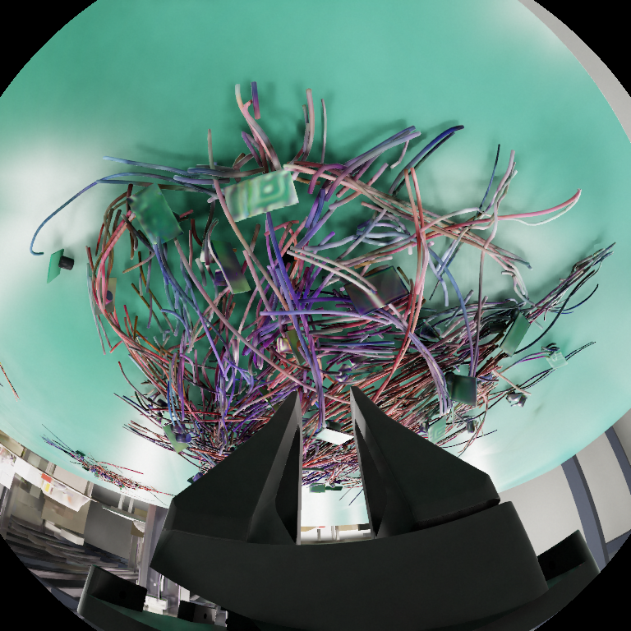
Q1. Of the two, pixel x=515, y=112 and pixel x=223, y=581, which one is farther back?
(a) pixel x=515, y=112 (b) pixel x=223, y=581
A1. a

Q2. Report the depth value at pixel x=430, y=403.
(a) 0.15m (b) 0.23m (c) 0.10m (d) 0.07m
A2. a

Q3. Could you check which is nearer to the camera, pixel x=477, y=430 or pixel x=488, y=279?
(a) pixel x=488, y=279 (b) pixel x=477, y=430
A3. a

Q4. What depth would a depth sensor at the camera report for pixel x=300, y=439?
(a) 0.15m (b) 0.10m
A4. b

